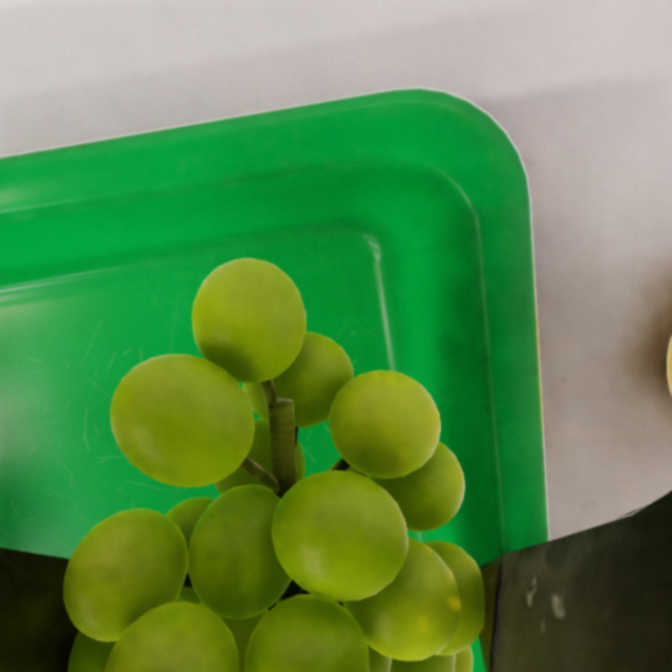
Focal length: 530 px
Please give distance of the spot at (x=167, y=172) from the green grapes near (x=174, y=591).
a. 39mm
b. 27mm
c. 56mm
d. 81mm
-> d. 81mm
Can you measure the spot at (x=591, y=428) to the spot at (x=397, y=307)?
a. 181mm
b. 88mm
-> b. 88mm
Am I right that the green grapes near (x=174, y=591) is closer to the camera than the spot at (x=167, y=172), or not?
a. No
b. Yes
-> b. Yes
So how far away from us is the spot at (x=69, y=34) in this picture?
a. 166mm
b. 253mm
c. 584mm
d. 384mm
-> a. 166mm
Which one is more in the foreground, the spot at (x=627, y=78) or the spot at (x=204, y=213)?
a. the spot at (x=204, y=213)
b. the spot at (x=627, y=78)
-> a. the spot at (x=204, y=213)
